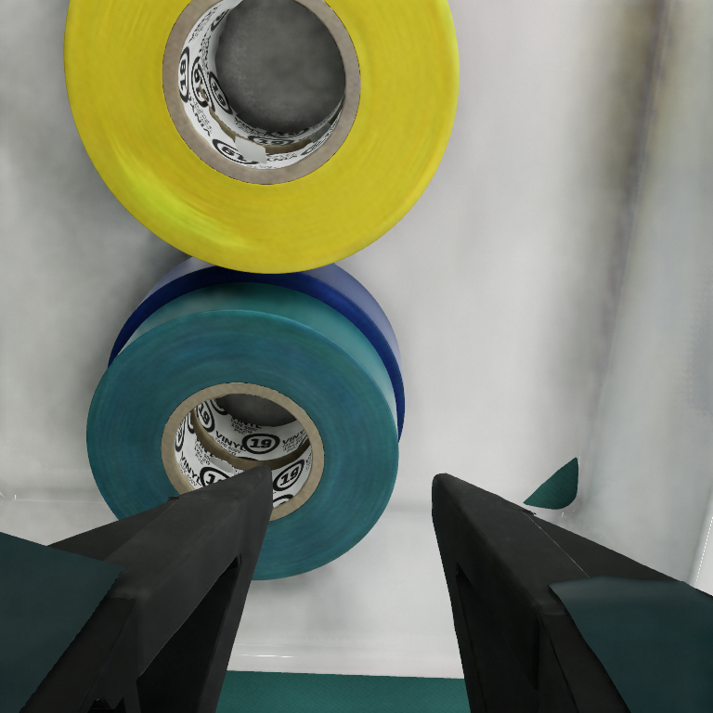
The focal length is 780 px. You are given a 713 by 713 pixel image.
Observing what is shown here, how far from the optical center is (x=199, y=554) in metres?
0.11

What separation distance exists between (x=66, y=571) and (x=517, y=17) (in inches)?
5.94

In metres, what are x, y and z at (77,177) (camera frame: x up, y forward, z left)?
(0.044, 0.194, 0.069)

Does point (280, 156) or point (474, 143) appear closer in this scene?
point (280, 156)

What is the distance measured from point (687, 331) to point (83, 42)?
14.3 cm

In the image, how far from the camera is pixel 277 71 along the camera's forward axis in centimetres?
18.3

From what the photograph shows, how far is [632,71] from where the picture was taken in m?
0.18

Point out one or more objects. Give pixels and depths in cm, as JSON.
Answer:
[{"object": "yellow tape roll", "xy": [384, 174], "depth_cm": 15.4}, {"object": "teal tape roll", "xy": [319, 505], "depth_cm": 18.6}]

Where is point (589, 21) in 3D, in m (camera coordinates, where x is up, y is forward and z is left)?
(0.076, 0.178, -0.053)

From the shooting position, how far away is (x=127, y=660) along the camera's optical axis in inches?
3.47

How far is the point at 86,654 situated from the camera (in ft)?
0.27

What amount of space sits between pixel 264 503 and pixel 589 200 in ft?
0.36

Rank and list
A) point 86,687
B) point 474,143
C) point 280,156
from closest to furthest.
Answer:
point 86,687 < point 280,156 < point 474,143

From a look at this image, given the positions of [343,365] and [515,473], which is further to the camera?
[515,473]

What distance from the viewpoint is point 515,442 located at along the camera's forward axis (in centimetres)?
22.3

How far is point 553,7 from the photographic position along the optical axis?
6.95 inches

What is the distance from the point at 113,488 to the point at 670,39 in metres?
0.17

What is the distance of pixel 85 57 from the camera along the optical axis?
147 mm
